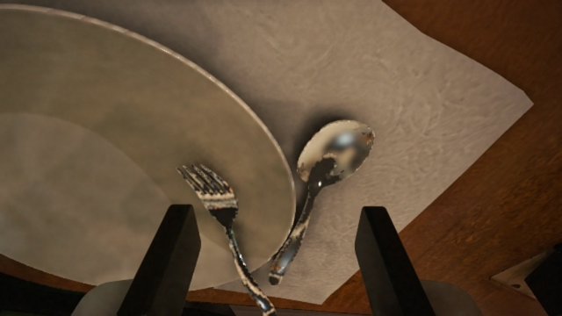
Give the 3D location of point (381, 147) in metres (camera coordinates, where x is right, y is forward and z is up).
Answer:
(0.065, 0.182, 0.007)

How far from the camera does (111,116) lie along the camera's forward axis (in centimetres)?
15.6

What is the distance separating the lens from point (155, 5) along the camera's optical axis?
12.9 centimetres

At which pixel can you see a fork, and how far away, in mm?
(219, 201), 195 mm

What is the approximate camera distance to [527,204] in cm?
22.2

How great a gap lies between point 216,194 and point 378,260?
0.435 feet

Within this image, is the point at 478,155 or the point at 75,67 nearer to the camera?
the point at 75,67

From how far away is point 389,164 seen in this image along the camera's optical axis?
19.2cm

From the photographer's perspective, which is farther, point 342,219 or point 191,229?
point 342,219

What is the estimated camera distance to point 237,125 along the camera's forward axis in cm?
14.4

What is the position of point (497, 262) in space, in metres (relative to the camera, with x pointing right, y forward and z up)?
(0.213, 0.278, -0.103)

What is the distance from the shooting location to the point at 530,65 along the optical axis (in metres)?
0.150

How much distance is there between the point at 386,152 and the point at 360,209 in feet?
0.188

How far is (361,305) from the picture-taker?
0.337m

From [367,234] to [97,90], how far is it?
14.4 cm

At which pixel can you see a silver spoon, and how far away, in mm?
(335, 156), 181 mm

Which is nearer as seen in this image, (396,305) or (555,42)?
(396,305)

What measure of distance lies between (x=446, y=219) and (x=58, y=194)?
11.54 inches

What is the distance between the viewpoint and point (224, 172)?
180 millimetres
